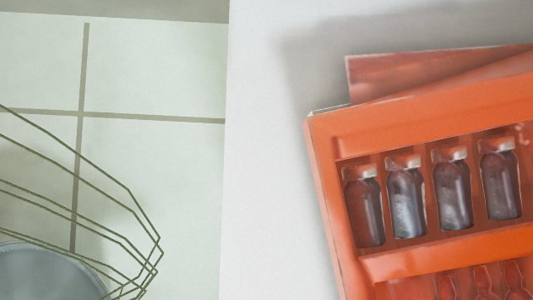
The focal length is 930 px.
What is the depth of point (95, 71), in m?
1.49
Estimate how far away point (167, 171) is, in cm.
148.0
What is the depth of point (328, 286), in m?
0.62
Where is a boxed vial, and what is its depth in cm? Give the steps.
Pixel: (448, 184)
Edges: (447, 147), (458, 229)
Apparent span = √((458 - 447)² + (229 - 147)²) = 83 px
Physical span ≈ 5.0 cm
Depth = focal length × physical span / apparent span = 930 × 5.0 / 83 = 56.0 cm
